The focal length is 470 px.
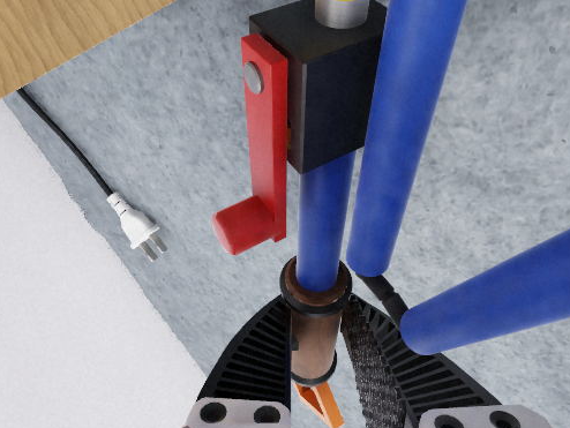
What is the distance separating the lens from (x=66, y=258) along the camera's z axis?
356 millimetres

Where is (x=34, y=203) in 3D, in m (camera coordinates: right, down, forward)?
(-0.182, -0.008, 0.335)

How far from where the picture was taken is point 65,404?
0.358 meters

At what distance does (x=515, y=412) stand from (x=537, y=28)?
107 millimetres

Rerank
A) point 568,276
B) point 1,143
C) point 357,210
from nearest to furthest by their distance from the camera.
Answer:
1. point 568,276
2. point 357,210
3. point 1,143

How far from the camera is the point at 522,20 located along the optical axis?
0.137 metres

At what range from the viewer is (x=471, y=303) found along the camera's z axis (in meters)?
0.067

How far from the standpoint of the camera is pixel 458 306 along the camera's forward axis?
0.070 meters

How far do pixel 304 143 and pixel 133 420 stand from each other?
0.407 m

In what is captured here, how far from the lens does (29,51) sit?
13.1cm

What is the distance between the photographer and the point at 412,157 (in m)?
0.070

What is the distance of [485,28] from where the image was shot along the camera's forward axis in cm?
14.3

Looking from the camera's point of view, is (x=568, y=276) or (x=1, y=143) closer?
(x=568, y=276)

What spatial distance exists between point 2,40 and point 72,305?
0.910 feet

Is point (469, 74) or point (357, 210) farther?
point (469, 74)

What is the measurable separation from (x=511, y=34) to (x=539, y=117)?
0.029 meters

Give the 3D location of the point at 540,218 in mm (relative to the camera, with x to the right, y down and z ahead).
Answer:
(95, 2, 177)

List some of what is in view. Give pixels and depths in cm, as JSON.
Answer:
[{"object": "white plug", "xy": [134, 227], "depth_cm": 31.7}]
